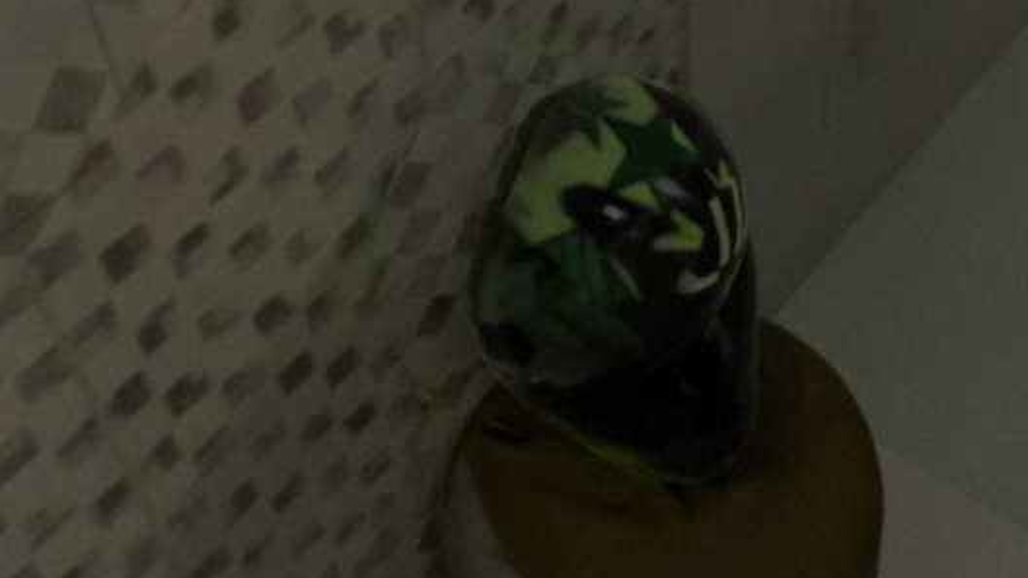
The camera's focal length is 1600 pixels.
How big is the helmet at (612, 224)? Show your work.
Real span: about 28.9 cm
Edges: (609, 461), (615, 78)
Span in the image = sqrt((615 - 609)^2 + (461 - 78)^2) = 383 px
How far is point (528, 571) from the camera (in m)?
1.257
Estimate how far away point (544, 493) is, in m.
1.302
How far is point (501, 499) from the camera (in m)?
1.302
